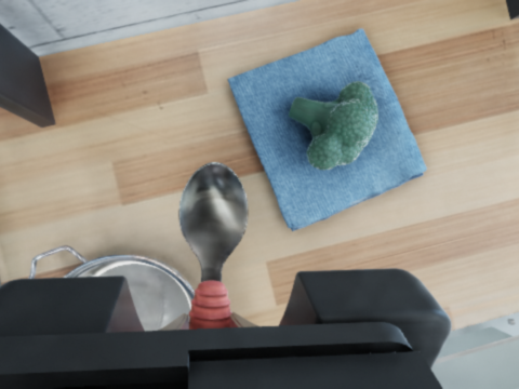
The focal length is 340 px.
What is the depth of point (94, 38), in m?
0.21
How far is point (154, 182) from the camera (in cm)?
22.4
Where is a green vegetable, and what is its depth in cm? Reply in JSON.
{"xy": [330, 124], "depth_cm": 19.7}
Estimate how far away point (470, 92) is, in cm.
23.3
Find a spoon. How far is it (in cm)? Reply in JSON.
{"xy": [211, 220], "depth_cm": 16.0}
